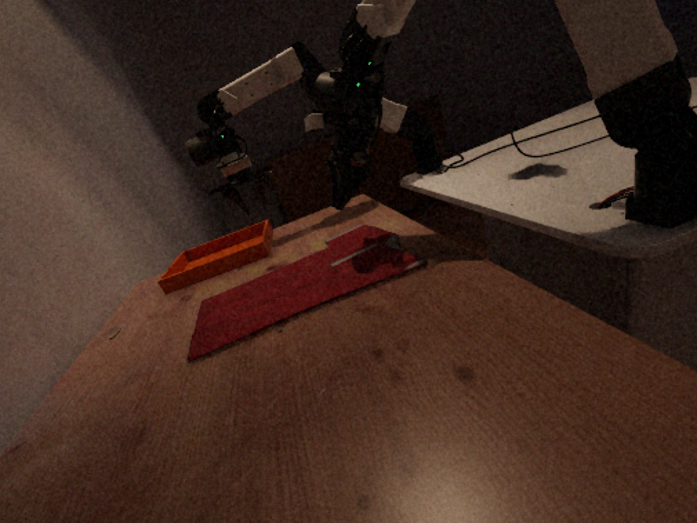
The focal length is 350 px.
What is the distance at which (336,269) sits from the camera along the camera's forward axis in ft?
2.031

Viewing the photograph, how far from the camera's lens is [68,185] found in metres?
0.921

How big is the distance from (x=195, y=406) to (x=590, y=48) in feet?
1.909

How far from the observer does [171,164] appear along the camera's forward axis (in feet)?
6.860

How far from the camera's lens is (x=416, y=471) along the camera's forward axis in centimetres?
26.2

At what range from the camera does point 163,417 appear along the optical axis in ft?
1.330

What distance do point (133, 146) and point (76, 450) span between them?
1527 millimetres

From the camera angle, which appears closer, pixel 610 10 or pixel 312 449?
pixel 312 449

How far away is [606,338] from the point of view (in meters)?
0.327

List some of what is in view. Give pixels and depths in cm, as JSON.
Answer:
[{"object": "box", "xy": [250, 239], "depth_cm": 101.4}]

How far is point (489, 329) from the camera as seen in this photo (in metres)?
0.382

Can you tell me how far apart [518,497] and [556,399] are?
9.0cm

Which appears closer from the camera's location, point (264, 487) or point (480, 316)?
point (264, 487)

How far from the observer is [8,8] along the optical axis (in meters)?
1.006

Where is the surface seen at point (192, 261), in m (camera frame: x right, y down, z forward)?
(-0.472, 0.006, 1.007)

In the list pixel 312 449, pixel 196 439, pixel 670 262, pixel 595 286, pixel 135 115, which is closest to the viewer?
pixel 312 449

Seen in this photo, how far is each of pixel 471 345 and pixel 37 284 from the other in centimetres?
82.0

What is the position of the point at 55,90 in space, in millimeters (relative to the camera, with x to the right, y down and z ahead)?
(-937, -536, 1077)
